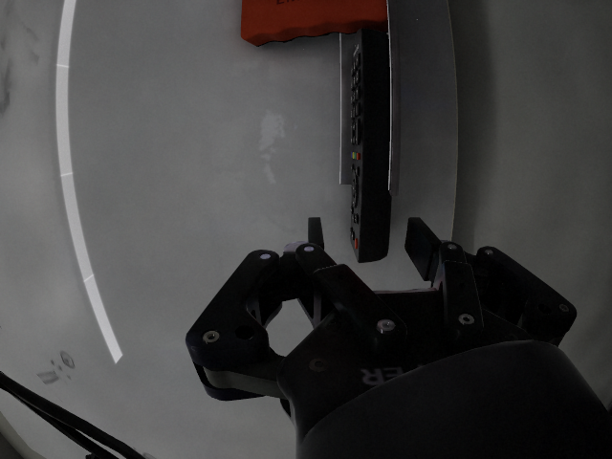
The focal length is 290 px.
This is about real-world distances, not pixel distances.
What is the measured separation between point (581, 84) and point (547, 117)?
9.1 cm

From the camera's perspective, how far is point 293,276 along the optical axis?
0.121 m

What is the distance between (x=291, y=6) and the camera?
0.536ft

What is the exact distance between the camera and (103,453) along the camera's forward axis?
65 mm

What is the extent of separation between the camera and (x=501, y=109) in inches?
9.15

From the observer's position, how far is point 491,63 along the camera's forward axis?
0.219 metres

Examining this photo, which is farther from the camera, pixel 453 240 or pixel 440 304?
pixel 453 240

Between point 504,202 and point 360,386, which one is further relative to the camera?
point 504,202

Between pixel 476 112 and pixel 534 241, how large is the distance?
169 millimetres

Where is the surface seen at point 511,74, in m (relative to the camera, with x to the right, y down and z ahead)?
(0.213, -0.161, 0.220)

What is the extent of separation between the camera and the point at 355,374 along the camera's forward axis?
68 millimetres

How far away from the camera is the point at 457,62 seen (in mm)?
222

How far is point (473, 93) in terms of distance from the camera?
23.0cm

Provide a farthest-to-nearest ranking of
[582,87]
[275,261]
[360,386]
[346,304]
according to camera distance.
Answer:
[582,87], [275,261], [346,304], [360,386]

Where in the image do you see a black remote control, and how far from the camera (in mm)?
[374, 139], 170 mm

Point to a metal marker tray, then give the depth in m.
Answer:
(395, 166), 0.171 m

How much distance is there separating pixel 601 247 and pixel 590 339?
0.200m

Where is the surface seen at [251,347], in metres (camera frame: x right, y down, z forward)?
(-0.015, 0.032, 0.074)

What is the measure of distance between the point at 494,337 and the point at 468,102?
9.56 inches
